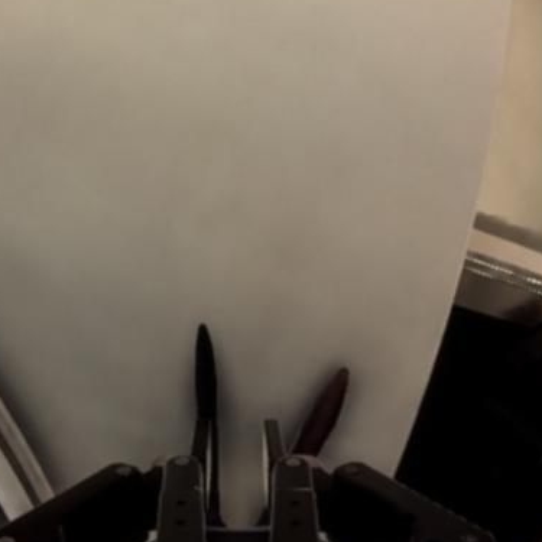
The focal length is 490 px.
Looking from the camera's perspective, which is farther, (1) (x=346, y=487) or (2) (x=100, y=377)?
(2) (x=100, y=377)

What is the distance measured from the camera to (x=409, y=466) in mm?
1156

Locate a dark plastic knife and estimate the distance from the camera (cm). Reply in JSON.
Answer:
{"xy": [327, 414], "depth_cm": 20.2}

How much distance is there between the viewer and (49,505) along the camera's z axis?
115mm

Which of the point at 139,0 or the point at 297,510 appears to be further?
the point at 139,0

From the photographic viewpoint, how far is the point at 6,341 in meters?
0.192

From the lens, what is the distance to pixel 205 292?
198mm

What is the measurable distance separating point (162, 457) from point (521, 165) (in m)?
0.350

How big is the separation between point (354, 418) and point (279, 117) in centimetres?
13.2

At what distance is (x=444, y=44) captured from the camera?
19.4cm

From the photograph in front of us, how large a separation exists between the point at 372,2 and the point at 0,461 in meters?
0.248

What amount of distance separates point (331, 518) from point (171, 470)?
53mm

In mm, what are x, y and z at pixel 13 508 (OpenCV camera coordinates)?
(-107, 97, 167)

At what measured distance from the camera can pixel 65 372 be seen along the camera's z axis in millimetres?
196

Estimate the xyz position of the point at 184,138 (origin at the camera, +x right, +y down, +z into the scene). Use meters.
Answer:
(-0.034, -0.054, 0.190)

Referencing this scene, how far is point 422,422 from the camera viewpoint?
45.05 inches

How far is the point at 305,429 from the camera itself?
20.2cm
